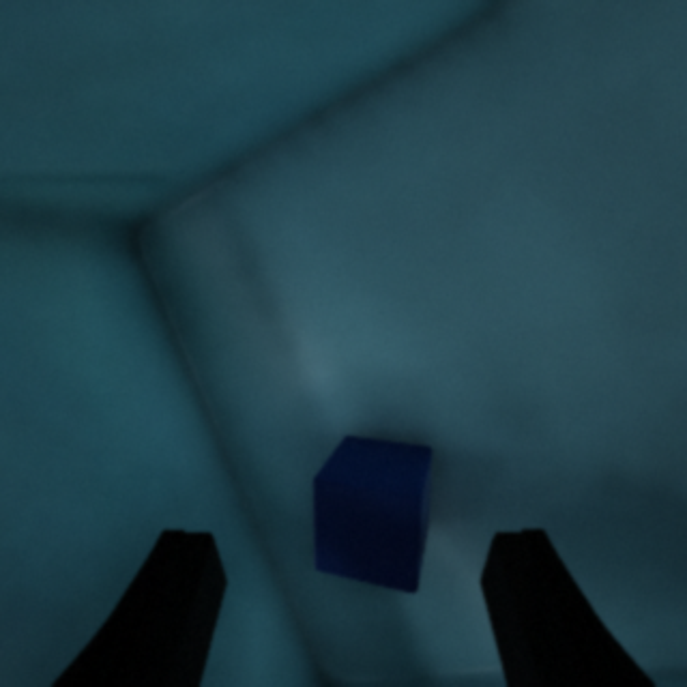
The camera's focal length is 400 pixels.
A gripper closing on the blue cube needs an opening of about 1.5 inches.
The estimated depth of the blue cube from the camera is 4.7 inches.
